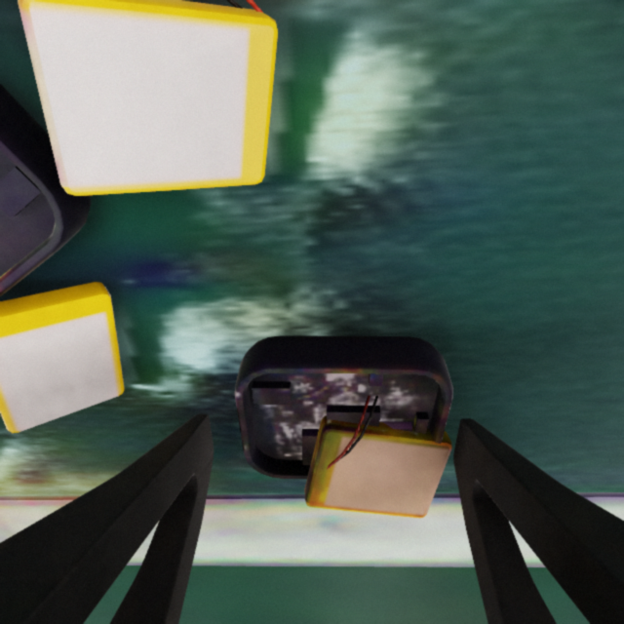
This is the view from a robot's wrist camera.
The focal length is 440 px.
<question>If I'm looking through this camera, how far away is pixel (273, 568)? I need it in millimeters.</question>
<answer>182 mm</answer>
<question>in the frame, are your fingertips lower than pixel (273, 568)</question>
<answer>no</answer>
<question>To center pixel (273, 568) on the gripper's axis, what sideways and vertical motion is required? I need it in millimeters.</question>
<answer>left: 22 mm; down: 97 mm</answer>
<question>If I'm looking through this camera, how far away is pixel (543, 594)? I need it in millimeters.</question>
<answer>186 mm</answer>
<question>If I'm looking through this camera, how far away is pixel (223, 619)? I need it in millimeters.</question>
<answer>213 mm</answer>
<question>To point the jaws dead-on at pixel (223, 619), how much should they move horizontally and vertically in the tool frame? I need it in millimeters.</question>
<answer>left: 49 mm; down: 149 mm</answer>
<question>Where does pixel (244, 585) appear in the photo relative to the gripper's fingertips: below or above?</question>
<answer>below</answer>
